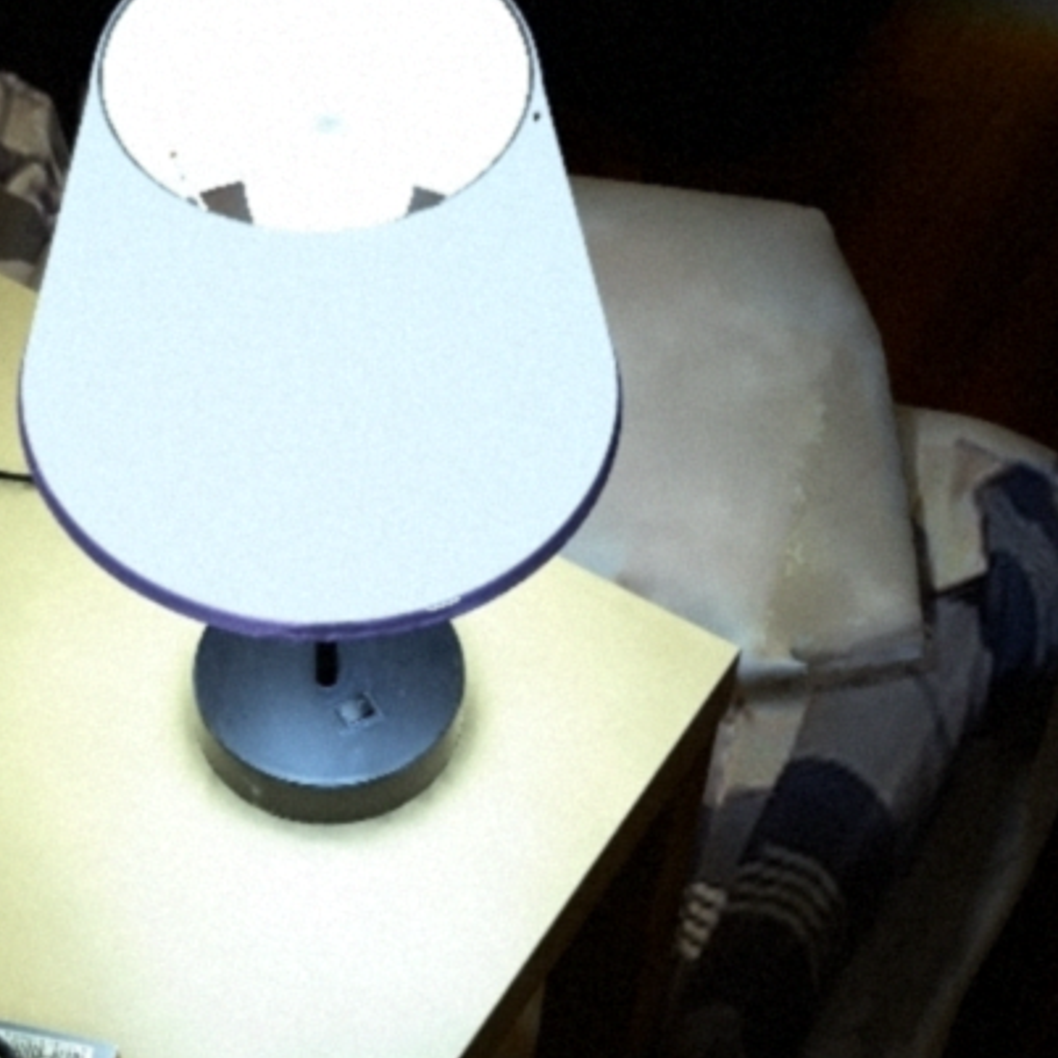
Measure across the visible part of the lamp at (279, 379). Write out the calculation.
True span ≈ 21.7 cm
Edges: (22, 447), (597, 296)
Apparent span = √((597 − 22)² + (447 − 296)²) = 594 px
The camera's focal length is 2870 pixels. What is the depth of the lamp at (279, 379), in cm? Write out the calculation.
Depth = focal length × true span ÷ apparent span = 2870 × 21.7 ÷ 594 = 104.8 cm
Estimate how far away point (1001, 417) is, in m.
2.74
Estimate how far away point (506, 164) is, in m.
0.92
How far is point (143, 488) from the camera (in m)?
1.00
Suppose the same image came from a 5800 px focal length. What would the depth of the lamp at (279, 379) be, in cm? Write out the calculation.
Depth = focal length × true span ÷ apparent span = 5800 × 21.7 ÷ 594 = 211.9 cm
